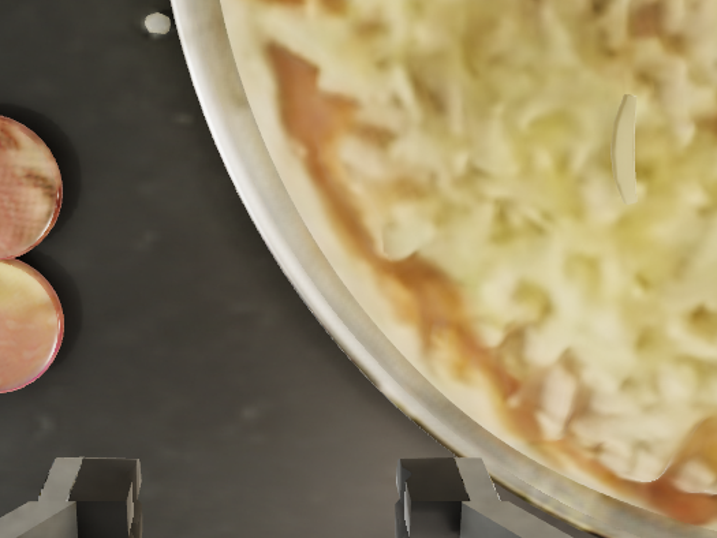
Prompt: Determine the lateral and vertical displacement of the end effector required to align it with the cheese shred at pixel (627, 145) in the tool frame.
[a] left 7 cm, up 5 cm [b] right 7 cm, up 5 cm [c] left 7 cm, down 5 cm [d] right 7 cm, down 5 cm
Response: [b]

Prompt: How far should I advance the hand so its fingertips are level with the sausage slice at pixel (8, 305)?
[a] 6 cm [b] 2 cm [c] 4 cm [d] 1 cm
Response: [a]

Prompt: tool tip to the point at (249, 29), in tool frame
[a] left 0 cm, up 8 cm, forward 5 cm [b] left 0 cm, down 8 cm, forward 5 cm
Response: [a]

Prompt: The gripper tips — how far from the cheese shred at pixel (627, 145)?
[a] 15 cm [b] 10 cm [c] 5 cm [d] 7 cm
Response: [b]

